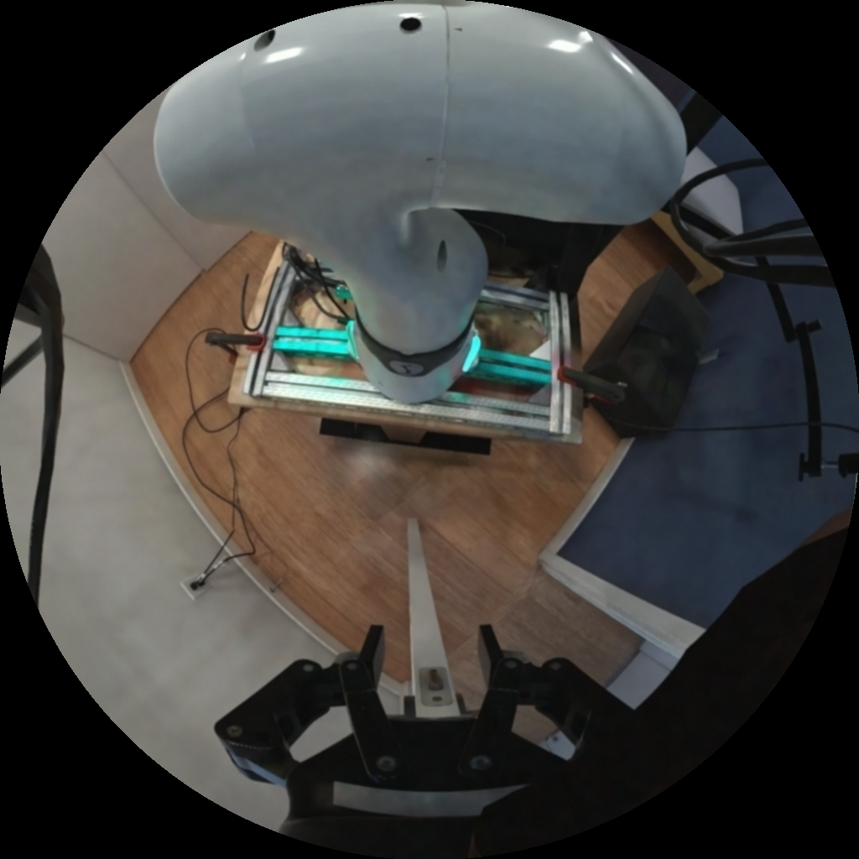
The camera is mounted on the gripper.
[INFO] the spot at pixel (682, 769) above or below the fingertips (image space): below
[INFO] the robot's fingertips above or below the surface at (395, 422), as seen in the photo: below
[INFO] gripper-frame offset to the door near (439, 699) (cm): 0.7 right / 10.2 down / 4.7 forward
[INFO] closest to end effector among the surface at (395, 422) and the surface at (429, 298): surface at (429, 298)
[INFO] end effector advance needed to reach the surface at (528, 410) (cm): 25.9
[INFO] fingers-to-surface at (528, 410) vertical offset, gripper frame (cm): 17.8 up
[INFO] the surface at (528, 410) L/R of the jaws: right
